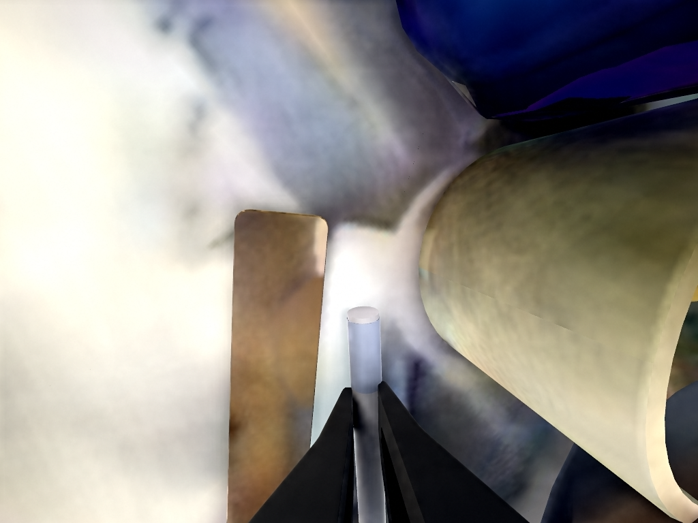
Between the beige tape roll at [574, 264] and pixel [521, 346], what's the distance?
22 mm
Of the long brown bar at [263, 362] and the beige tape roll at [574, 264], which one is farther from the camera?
The long brown bar
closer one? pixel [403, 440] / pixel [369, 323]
Pixel [403, 440]
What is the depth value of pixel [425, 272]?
100 mm
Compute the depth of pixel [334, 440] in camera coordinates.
70 mm
